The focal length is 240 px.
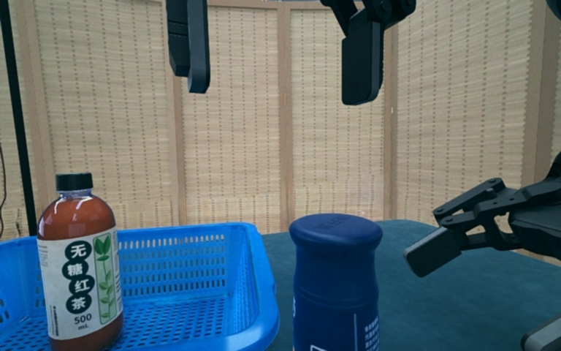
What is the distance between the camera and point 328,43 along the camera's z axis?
45.27 inches

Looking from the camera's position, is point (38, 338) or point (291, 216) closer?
point (38, 338)

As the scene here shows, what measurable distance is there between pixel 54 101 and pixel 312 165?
112.1cm

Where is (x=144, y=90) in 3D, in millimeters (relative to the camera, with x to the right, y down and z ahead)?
(-602, -376, 1072)

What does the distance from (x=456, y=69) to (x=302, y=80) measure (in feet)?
2.025

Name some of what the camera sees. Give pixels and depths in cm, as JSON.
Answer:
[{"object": "blue basket", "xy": [245, 273], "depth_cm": 26.7}, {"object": "tea bottle", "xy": [90, 275], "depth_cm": 24.9}]

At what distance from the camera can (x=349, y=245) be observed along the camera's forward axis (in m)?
0.111

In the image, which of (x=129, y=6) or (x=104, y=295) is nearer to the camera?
(x=104, y=295)

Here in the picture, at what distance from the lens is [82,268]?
0.799ft

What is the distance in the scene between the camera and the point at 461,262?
1.528 ft

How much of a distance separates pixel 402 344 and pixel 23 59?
145.3cm

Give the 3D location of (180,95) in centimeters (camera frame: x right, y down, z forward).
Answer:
(-45.0, -36.1, 109.3)

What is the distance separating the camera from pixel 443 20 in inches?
37.79

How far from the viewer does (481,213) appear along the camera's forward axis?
169 millimetres

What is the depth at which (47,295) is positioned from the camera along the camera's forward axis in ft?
0.791

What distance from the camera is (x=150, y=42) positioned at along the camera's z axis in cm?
106.2

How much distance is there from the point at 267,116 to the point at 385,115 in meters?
0.572

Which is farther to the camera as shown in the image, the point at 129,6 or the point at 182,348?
the point at 129,6
